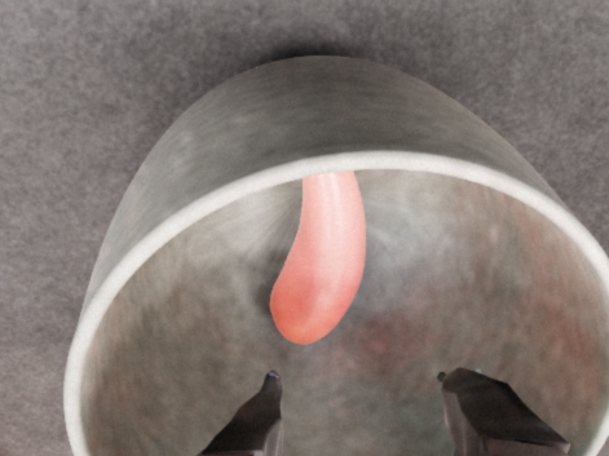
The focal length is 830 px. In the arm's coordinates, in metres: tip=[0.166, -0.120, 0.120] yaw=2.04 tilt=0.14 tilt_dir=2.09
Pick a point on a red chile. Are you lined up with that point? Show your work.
Red chile: pixel (312, 301)
Going straight down, the gripper lands at: (333, 251)
Gap right in the image ≈ -0.005 m
Gap up in the image ≈ -0.015 m
Image right, in the arm's axes = (cos(yaw), sin(yaw)) = (cos(2.04), sin(2.04)) = (-0.452, 0.892)
Image up, in the arm's axes = (-sin(yaw), cos(yaw)) = (-0.892, -0.452)
Move = gap right · image right + gap up · image up = -0.005 · (-0.452, 0.892) + (-0.015) · (-0.892, -0.452) = (0.016, 0.002) m
New position = tip + move = (0.166, -0.120) + (0.016, 0.002) = (0.182, -0.118) m
Length of the move = √(0.016² + 0.002²) = 0.016 m
Lined up (within 0.02 m)? 0.016 < 0.02, so yes
